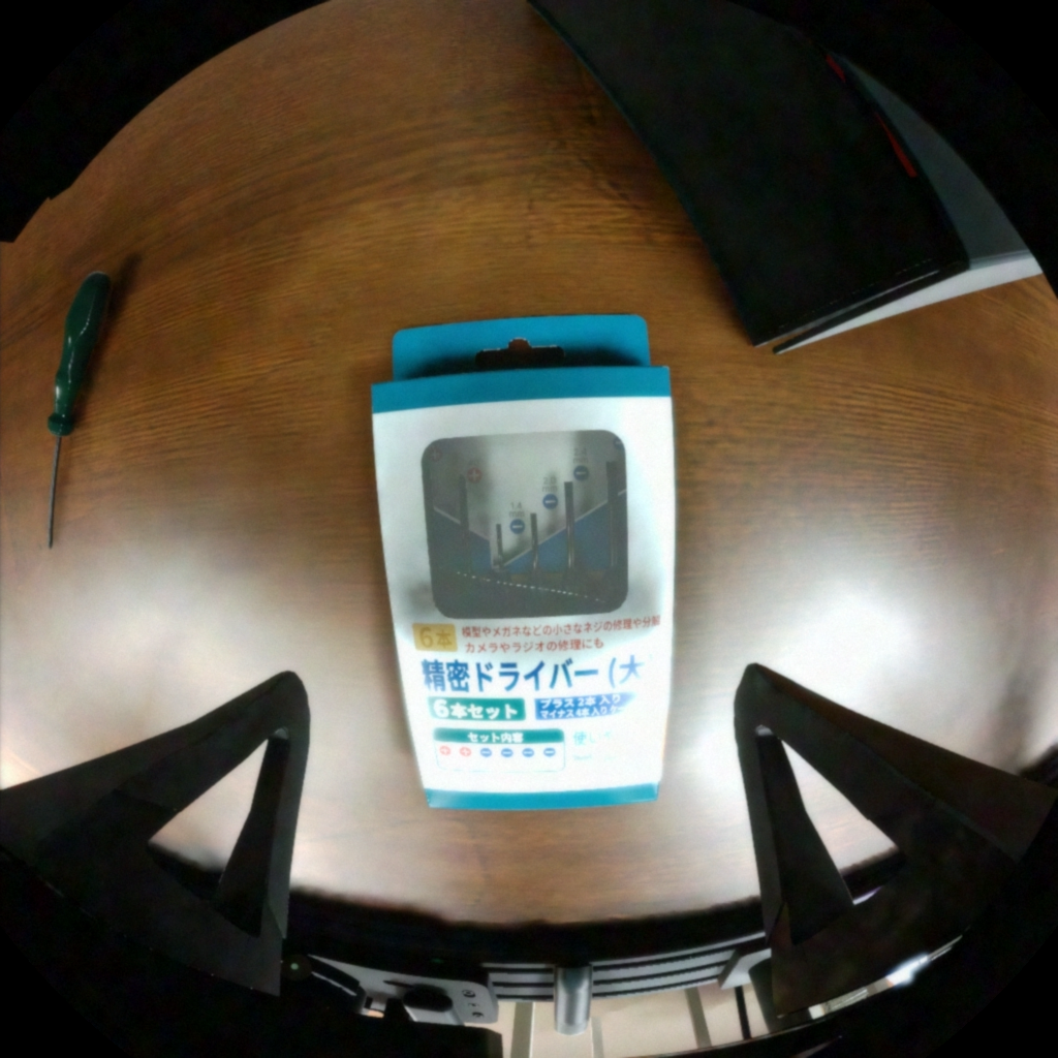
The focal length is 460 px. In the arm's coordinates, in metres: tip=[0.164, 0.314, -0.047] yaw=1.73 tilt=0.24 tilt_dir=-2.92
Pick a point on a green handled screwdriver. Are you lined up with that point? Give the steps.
Green handled screwdriver: at (85, 308)
Spot straight below the gripper: (521, 660)
Gap right in the image ≈ -0.176 m
Gap up in the image ≈ 0.130 m
Image right, in the arm's axes = (cos(yaw), sin(yaw)) = (cos(1.73), sin(1.73)) = (-0.159, 0.987)
Image up, in the arm's axes = (-sin(yaw), cos(yaw)) = (-0.987, -0.159)
Move = gap right × image right + gap up × image up = -0.176 × (-0.159, 0.987) + 0.130 × (-0.987, -0.159) = (-0.100, -0.194) m
Goal = tip + move = (0.164, 0.314) + (-0.100, -0.194) = (0.064, 0.120) m
Distance to move = √((-0.100)² + (-0.194)²) = 0.218 m
Lined up (within 0.02 m)? 0.218 ≥ 0.02, so no
